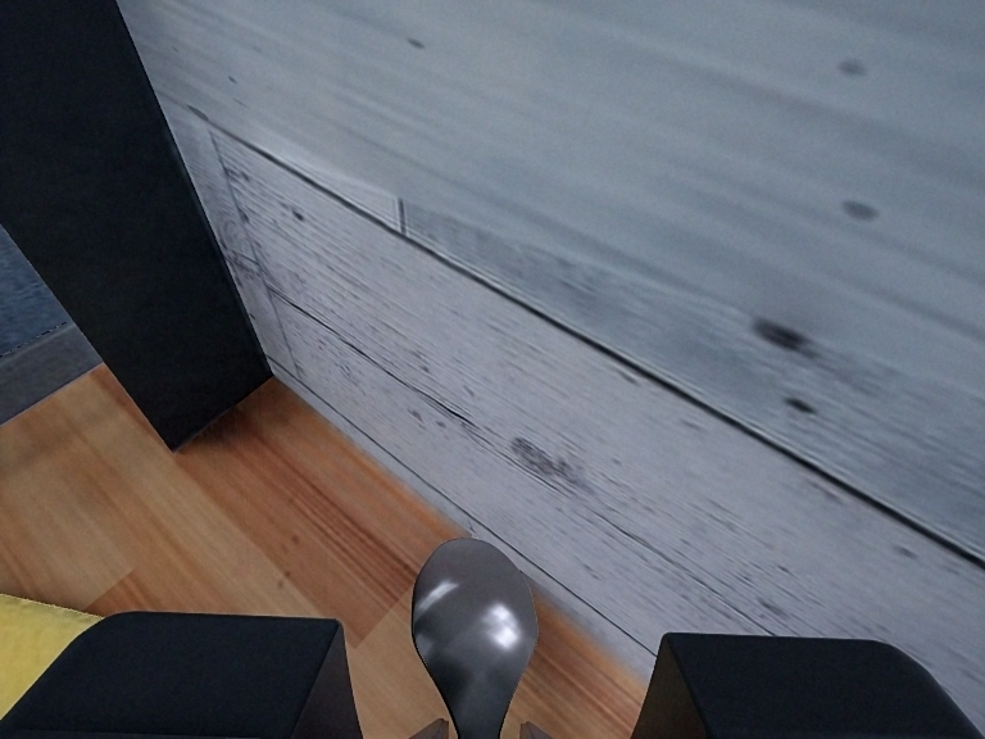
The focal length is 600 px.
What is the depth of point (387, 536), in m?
0.205
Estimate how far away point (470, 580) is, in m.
0.154
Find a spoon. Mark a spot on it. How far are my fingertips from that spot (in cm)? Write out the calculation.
Where the fingertips would meet: at (481, 737), depth ≈ 14.1 cm
Spoon: at (471, 660), depth ≈ 14.1 cm
Ahead = object depth − fingertip depth = 14.1 − 14.1 = 0.0 cm
Right of the fingertips ≈ -0.2 cm
Down from the fingertips ≈ -1.8 cm
Distance = √(ahead² + right² + down²) = √(0.0² + (-0.2)² + (-1.8)²) = 1.8 cm
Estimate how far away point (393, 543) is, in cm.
20.4
